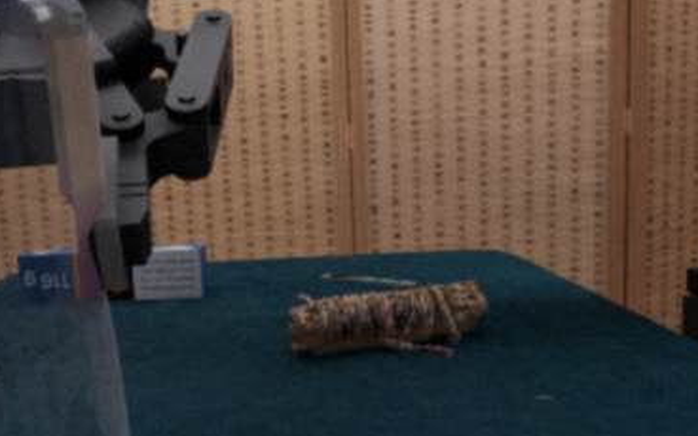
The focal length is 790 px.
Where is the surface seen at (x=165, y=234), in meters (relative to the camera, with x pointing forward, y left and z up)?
(1.587, 0.376, -0.033)

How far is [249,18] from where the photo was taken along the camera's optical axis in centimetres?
152.9

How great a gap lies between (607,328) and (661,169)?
3.094ft

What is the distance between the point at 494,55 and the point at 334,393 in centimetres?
110.8

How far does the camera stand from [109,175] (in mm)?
189

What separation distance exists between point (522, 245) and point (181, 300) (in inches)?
34.08

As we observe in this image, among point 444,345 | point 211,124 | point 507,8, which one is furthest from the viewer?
point 507,8

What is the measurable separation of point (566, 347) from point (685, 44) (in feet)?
3.631

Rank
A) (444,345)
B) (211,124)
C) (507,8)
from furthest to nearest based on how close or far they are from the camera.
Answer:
(507,8)
(444,345)
(211,124)

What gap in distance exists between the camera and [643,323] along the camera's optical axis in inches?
27.72

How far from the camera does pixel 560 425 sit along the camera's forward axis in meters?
0.468

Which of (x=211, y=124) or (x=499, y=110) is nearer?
(x=211, y=124)

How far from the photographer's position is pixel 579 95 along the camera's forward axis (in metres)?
1.517

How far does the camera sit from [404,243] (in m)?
1.568

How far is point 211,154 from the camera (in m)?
0.229

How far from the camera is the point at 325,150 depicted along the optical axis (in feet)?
5.069

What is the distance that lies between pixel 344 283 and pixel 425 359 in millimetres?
329

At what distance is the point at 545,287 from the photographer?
0.872 m

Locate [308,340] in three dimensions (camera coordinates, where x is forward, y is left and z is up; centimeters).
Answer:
(61.6, 3.2, -9.6)

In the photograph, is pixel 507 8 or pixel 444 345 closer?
pixel 444 345

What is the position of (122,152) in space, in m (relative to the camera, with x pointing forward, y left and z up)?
(0.203, 0.060, 0.017)

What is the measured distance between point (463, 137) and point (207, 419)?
44.57 inches
